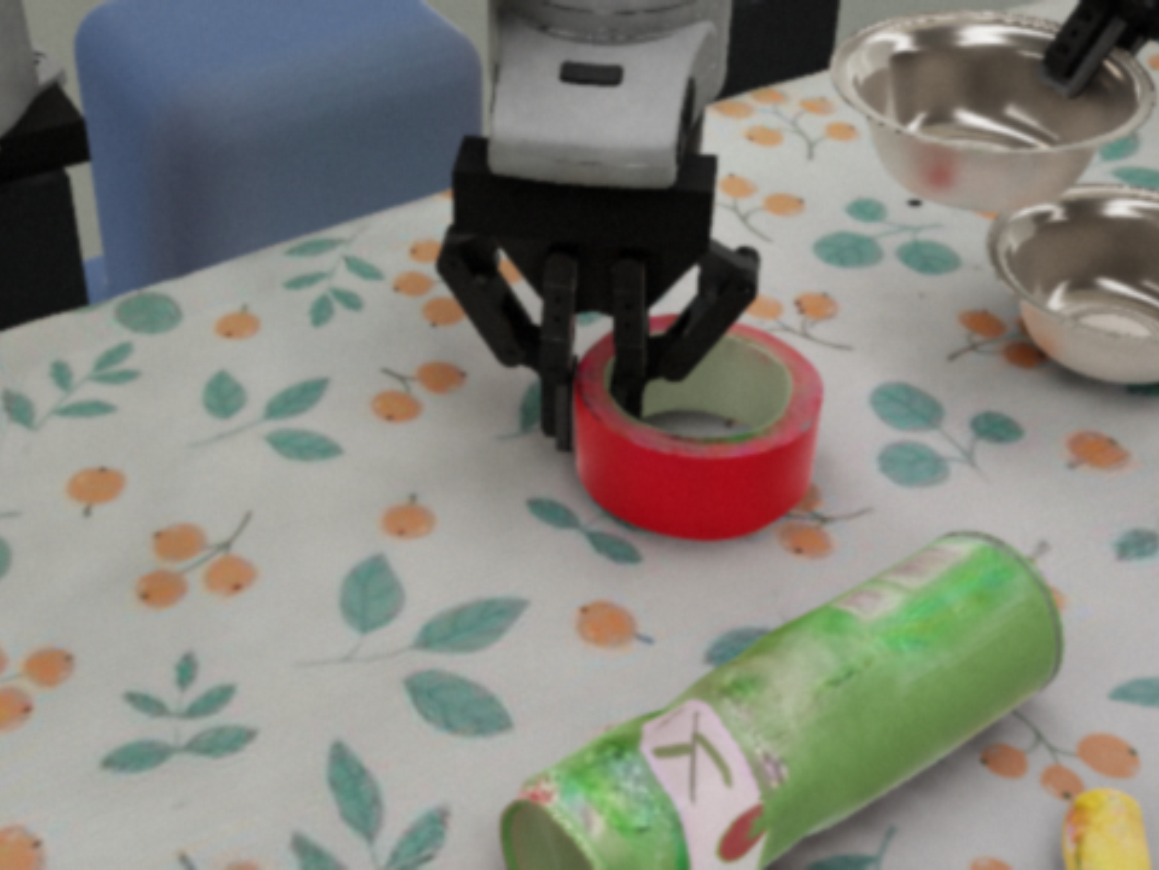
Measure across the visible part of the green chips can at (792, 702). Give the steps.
Actual size ≈ 6.6 cm
Endpoints: (755, 640), (857, 809)
Apparent size = √((857 - 755)² + (809 - 640)²) = 197 px
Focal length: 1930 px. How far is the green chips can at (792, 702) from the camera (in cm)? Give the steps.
Depth = focal length × actual size / apparent size = 1930 × 6.6 / 197 = 64.7 cm
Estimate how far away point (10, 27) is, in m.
1.00
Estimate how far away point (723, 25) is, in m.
0.69
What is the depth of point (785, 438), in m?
0.77
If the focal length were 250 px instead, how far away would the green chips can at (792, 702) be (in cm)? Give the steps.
Depth = focal length × actual size / apparent size = 250 × 6.6 / 197 = 8.4 cm
